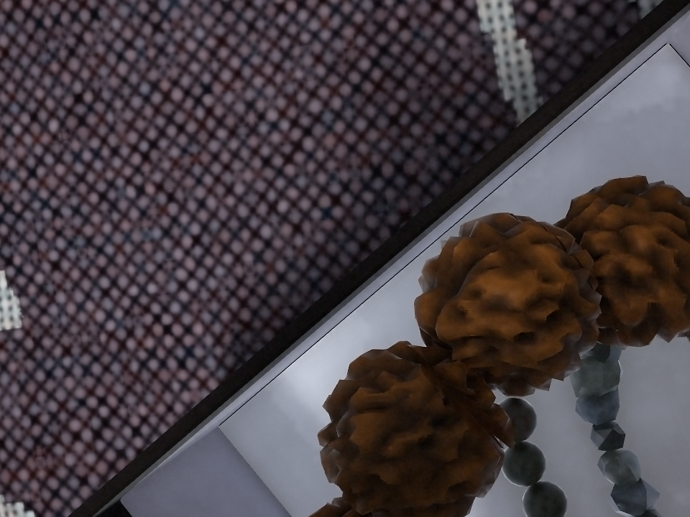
[INFO] nearest pick (the brown bead bracelet @ <594, 266>, the grey blue bead bracelet @ <632, 497>): brown bead bracelet
[INFO] nearest pick (the point at <688, 401>, the point at <586, 248>): point at <586, 248>
[INFO] distance from camera to the point at <303, 406> (mm): 188
